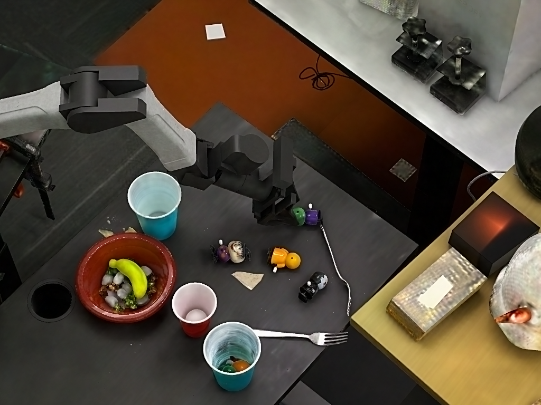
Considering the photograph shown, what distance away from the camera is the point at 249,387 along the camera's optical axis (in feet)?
7.690

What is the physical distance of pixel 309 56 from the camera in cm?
359.7

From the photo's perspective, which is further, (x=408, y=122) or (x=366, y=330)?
(x=408, y=122)

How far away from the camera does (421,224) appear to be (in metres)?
3.133

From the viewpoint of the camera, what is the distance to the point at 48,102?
2.151 metres

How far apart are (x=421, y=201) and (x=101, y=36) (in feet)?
3.553

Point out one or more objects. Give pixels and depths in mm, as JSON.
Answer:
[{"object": "small box", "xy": [427, 307], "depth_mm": 2344}, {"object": "black clamps", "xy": [416, 55], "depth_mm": 2748}, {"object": "silver fork", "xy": [319, 339], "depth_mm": 2387}, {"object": "teal cup", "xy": [241, 345], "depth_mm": 2327}, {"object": "green purple toy", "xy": [313, 220], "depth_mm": 2486}]

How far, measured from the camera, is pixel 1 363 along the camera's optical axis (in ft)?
7.762

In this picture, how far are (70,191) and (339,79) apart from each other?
765 mm

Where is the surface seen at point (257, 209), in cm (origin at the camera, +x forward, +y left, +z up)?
(241.6, 2.4, -1.2)

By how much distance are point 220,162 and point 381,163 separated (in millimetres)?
1175

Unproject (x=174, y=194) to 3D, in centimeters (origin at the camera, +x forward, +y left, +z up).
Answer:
(244.4, 17.5, 1.5)

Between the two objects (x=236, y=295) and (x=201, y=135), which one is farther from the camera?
(x=201, y=135)

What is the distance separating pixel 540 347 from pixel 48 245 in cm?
144.4

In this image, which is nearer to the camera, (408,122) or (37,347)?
(37,347)

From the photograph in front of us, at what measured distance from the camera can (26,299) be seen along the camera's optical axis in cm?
242.8

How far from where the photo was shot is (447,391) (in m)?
2.314

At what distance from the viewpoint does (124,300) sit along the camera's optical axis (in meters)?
2.415
